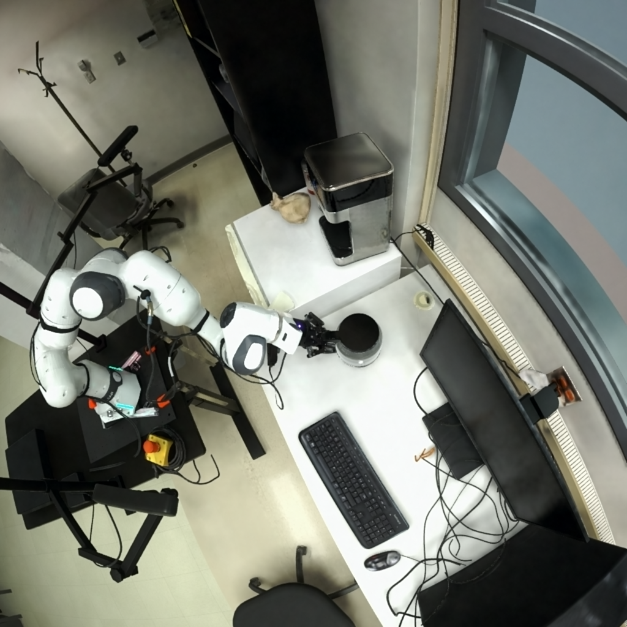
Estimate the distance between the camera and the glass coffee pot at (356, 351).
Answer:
88.7 centimetres
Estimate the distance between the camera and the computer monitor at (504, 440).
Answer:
54.1 centimetres
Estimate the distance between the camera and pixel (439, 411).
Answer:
92.4 centimetres
